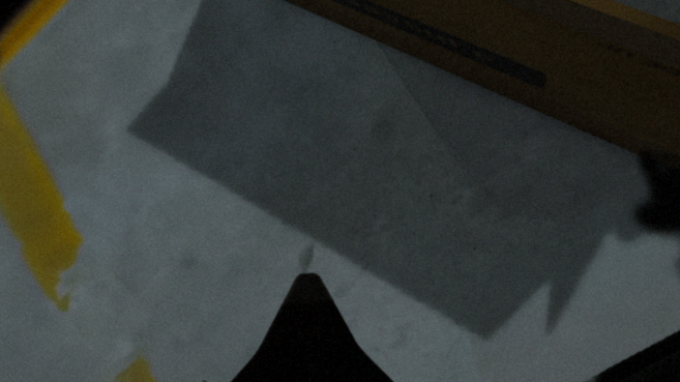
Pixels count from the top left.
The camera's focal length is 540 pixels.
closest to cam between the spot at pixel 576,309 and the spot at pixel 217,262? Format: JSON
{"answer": "spot at pixel 576,309"}
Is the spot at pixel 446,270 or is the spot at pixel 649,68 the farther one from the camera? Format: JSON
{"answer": "spot at pixel 446,270"}
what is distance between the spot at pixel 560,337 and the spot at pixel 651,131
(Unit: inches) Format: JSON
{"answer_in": 10.3}
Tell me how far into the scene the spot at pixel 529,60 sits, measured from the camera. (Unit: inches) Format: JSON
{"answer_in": 15.8}
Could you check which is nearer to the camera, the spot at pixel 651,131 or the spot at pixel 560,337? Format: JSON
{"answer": "spot at pixel 651,131"}
